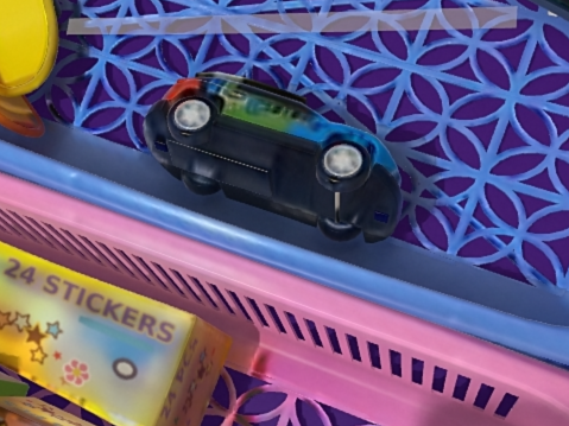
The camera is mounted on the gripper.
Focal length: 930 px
Operator: distance from the yellow sticker box seen at <118, 329> to the toy car seen at <196, 139> (m)?
Robot: 0.049
Operator: How far does the toy car seen at <196, 139> extend at its longest (m)?
Robot: 0.064
